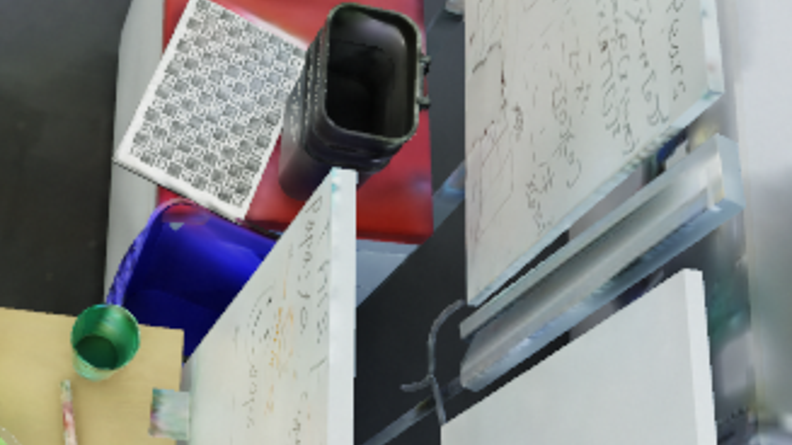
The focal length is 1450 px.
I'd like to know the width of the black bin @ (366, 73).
I'd say 0.14 m.
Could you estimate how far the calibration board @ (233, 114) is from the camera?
About 2.03 m from the camera.
